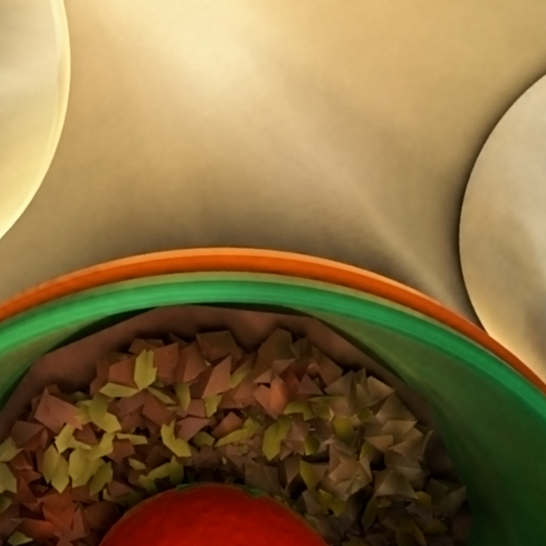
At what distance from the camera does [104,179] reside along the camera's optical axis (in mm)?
155

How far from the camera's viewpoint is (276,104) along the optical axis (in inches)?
6.10

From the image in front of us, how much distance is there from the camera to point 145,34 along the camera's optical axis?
0.490 ft

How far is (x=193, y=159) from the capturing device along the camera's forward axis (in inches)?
6.14

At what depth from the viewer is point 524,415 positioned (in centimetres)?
11.0

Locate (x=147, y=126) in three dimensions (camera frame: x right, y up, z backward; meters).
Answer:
(-0.023, 0.027, -0.154)

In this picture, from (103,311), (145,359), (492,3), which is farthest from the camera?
(492,3)

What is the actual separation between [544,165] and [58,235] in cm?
8.6

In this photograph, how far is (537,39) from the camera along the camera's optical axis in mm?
157

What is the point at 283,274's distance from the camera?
0.106m

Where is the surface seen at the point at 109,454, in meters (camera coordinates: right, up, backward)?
(-0.027, -0.029, -0.137)

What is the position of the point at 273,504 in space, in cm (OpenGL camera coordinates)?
(0.0, -3.5, -13.0)

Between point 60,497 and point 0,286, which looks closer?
point 60,497

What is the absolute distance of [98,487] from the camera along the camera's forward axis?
13.5 centimetres

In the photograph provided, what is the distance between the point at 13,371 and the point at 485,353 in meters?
0.074

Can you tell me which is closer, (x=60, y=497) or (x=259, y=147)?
(x=60, y=497)

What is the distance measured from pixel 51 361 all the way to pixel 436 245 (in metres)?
0.075

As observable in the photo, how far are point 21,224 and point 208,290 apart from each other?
0.072 meters

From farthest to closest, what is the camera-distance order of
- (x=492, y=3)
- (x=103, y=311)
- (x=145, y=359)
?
1. (x=492, y=3)
2. (x=145, y=359)
3. (x=103, y=311)

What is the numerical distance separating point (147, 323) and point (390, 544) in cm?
5.6

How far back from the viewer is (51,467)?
132 mm

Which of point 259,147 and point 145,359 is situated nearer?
point 145,359

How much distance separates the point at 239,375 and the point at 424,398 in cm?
3.3
